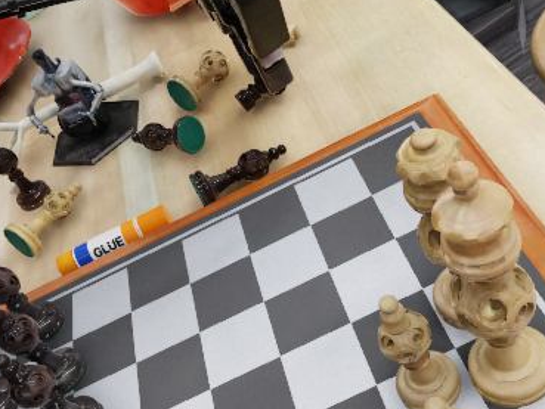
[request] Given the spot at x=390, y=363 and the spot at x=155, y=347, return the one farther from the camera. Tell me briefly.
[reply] The more distant is the spot at x=155, y=347.
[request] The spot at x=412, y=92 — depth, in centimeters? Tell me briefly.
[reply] 48.7cm, roughly.
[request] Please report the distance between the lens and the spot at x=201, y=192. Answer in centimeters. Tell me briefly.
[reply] 46.5cm.
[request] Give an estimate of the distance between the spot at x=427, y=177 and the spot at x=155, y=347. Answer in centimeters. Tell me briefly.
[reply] Roughly 20.1cm in a straight line.
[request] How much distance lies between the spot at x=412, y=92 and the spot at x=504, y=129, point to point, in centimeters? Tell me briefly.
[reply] Estimated: 8.4cm.
